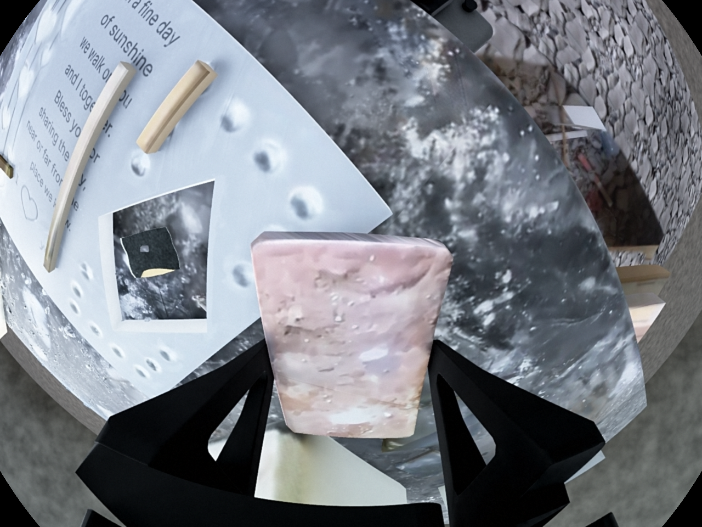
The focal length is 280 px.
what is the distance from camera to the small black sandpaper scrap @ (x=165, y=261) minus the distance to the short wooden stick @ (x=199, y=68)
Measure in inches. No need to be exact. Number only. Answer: 2
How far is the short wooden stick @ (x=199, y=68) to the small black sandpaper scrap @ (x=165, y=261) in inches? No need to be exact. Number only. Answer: 4
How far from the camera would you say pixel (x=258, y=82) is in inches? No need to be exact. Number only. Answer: 4
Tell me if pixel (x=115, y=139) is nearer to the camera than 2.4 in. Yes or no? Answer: no
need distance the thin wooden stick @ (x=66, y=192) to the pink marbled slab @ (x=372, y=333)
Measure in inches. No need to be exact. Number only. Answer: 7
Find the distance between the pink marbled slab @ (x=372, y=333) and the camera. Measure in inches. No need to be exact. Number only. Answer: 4
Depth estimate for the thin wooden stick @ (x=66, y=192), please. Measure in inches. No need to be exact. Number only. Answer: 4
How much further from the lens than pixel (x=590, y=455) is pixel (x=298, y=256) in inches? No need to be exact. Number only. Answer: 2
